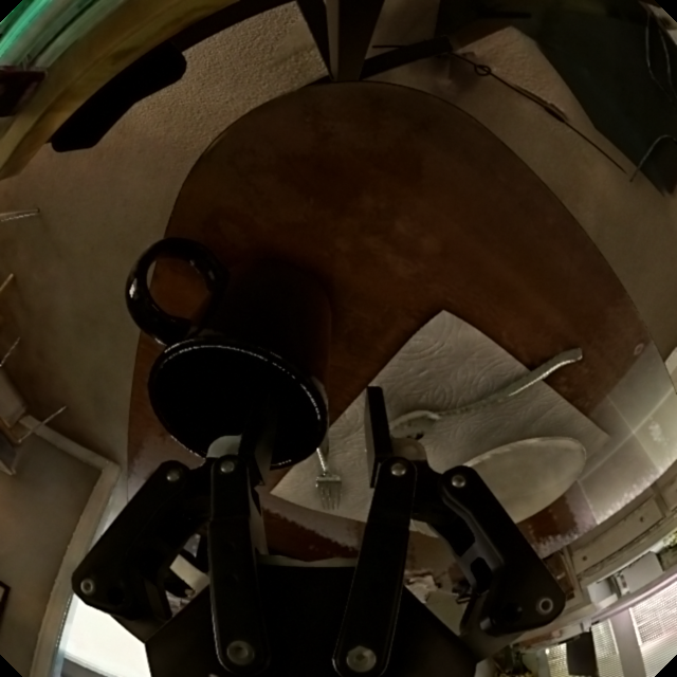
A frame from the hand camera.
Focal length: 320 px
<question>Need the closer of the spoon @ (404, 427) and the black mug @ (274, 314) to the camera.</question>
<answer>the black mug</answer>
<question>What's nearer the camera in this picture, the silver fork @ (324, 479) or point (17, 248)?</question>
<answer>the silver fork @ (324, 479)</answer>
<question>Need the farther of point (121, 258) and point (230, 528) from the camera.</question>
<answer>point (121, 258)</answer>
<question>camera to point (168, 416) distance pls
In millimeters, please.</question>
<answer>136 millimeters</answer>
